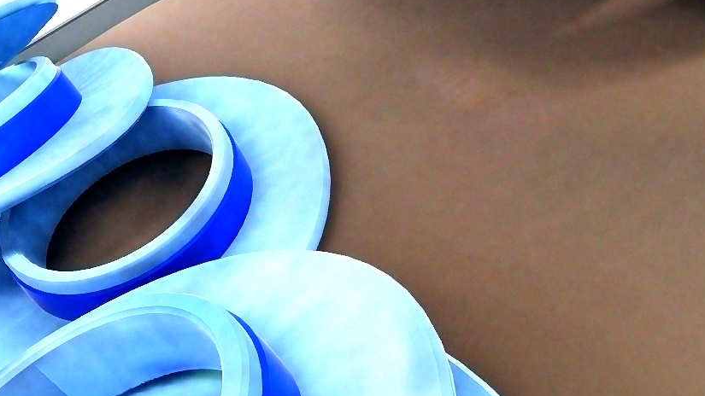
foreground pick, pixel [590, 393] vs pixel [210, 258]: Pixel [590, 393].
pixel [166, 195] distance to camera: 25.1 cm.
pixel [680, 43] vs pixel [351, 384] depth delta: 11.2 cm.
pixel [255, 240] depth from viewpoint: 22.0 cm.
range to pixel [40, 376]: 15.2 cm.
